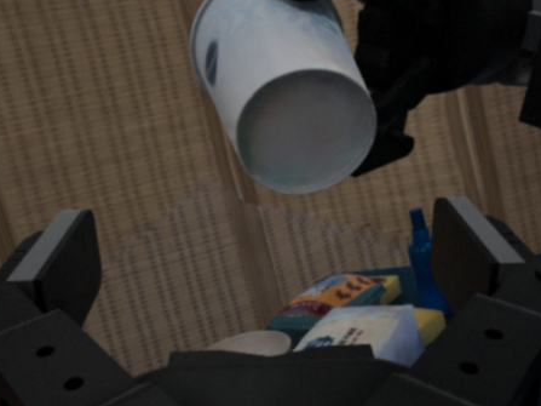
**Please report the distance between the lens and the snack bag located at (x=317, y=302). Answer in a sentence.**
The range from the camera to the snack bag located at (x=317, y=302) is 72.0 centimetres.

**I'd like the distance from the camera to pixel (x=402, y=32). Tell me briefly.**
Measured from the camera, pixel (x=402, y=32) is 28.6 centimetres away.

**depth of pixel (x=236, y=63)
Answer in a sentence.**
Seen from the camera, pixel (x=236, y=63) lies at a depth of 21.7 centimetres.

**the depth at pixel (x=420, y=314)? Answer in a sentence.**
Relative to the camera, pixel (x=420, y=314) sits at a depth of 73.9 centimetres.

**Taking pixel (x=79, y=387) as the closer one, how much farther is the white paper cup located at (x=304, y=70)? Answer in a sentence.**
How much farther the white paper cup located at (x=304, y=70) is than pixel (x=79, y=387) from the camera: 12.0 centimetres.

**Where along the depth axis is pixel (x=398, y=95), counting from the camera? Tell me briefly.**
Pixel (x=398, y=95) has a depth from the camera of 29.6 centimetres.

